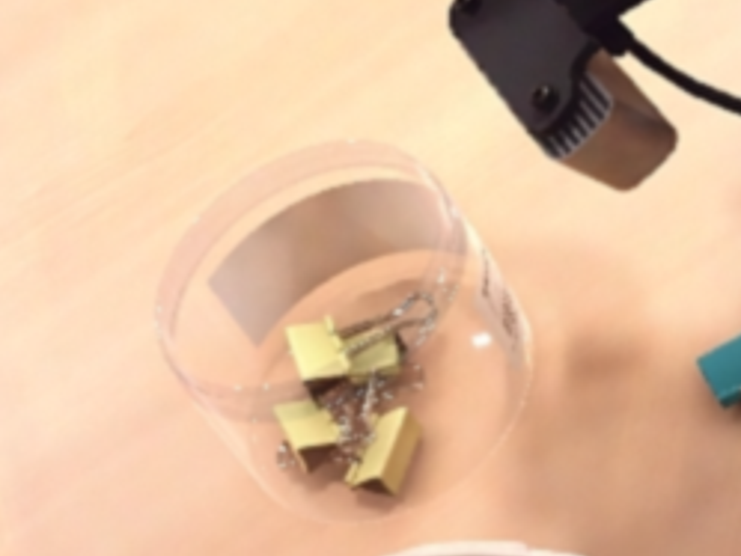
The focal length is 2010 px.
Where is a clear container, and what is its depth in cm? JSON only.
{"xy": [388, 402], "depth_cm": 56.9}
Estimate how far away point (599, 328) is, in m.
0.620
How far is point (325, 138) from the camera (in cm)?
73.9
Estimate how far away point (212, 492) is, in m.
0.643
